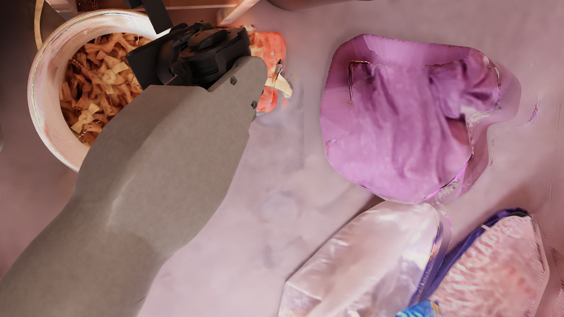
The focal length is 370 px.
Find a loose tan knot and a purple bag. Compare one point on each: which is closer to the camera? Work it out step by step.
Loose tan knot: at (105, 78), depth ~ 74.4 cm
Purple bag: at (389, 109), depth ~ 100.1 cm
Depths: 74.4 < 100.1
Closer to the camera: loose tan knot
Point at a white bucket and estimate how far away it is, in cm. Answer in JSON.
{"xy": [53, 137], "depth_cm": 65.3}
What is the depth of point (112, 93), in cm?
75.9
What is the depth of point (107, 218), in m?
0.259
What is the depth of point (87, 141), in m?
0.771
